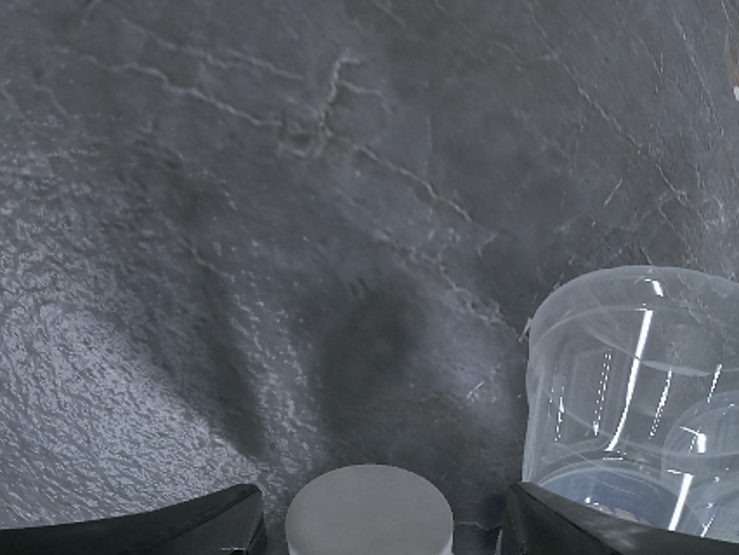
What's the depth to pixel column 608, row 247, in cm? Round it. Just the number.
11
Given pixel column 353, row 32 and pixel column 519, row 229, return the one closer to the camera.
pixel column 353, row 32
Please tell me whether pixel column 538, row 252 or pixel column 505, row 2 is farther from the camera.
pixel column 538, row 252
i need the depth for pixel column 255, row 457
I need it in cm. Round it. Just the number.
10
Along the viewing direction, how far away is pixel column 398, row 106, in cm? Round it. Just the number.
9
